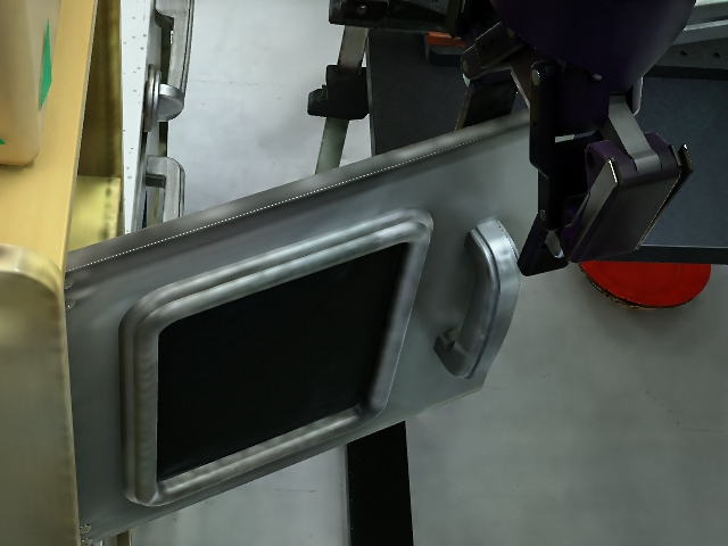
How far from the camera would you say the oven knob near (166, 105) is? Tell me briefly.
Approximately 124 cm.
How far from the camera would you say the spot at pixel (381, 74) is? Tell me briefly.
Approximately 103 cm.
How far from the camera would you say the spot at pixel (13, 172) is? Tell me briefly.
Approximately 56 cm.
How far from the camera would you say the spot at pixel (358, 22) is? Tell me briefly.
Approximately 102 cm.
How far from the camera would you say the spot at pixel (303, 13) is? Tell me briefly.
Approximately 206 cm.
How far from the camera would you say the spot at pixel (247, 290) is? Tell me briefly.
Approximately 60 cm.
